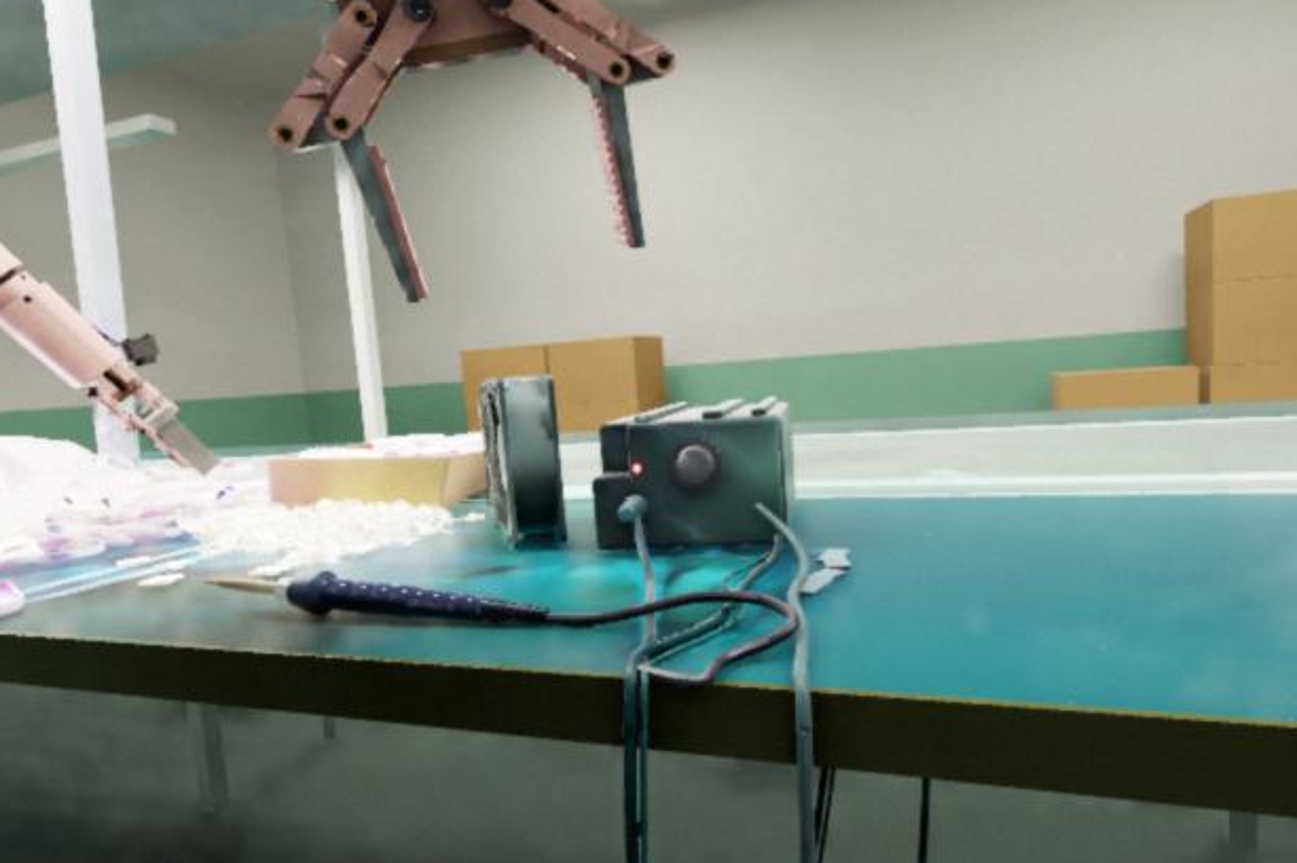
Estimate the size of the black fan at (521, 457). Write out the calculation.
True size ≈ 11.3 cm
Endpoints: (514, 378), (528, 532)
Size in pixels = √((528 − 514)² + (532 − 378)²) = 155 px
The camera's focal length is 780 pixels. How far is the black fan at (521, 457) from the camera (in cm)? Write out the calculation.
Depth = focal length × true size / size in pixels = 780 × 11.3 / 155 = 56.9 cm
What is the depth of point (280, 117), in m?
0.264
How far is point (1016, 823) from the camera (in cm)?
142.0
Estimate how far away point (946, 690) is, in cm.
27.1
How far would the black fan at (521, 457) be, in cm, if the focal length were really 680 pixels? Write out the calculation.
Depth = focal length × true size / size in pixels = 680 × 11.3 / 155 = 49.6 cm
